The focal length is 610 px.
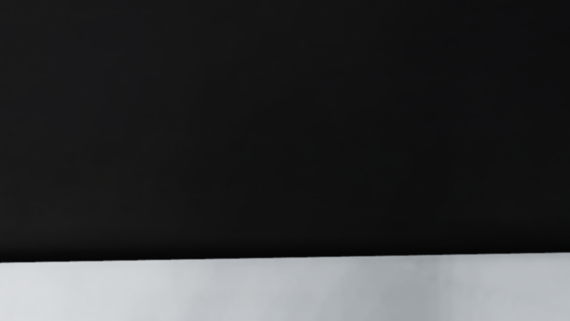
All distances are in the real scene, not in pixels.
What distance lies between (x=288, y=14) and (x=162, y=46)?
0.035 meters

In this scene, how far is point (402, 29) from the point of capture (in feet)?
0.541

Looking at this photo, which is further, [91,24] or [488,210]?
[91,24]

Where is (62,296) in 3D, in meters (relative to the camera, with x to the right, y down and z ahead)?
(-0.051, 0.031, 0.138)

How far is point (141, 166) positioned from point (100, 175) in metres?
0.011

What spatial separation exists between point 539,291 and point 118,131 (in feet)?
0.352

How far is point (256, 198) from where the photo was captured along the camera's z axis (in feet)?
0.495

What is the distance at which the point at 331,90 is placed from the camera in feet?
0.524

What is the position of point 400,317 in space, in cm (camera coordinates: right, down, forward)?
(2.5, 3.4, 13.4)

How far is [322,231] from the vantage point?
14.8 centimetres

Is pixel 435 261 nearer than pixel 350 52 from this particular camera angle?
Yes

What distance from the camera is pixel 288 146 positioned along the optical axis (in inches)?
6.10

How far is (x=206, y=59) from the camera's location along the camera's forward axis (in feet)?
0.537

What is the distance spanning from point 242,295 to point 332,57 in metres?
0.066

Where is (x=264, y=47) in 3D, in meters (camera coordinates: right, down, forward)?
(-0.005, -0.030, 0.164)

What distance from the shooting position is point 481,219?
0.147 metres

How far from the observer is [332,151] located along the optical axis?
15.4cm

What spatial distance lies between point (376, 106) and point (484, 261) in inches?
1.83

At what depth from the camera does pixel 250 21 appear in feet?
0.548

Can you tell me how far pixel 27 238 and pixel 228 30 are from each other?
7.5 centimetres

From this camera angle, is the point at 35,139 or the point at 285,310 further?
the point at 35,139
